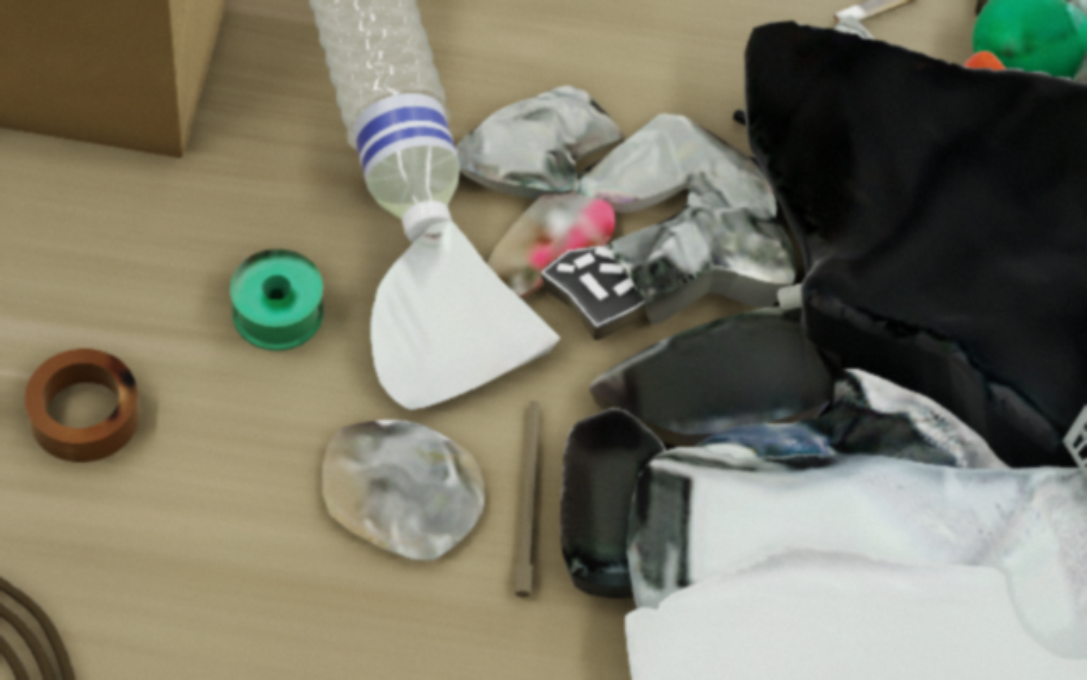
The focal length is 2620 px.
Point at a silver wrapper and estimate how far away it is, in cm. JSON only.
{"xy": [722, 238], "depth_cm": 141.0}
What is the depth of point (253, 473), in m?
1.360
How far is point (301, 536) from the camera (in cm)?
134.2
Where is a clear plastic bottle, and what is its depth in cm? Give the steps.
Position in the image: (403, 143)
Opposite edges: (344, 126), (444, 96)
Apparent size = sqrt((444 - 344)^2 + (126 - 96)^2) = 104 px
Physical size: about 5.9 cm
Distance from the camera = focal length * physical size / apparent size = 2620 * 5.9 / 104 = 148.6 cm
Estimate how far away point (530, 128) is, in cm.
146.3
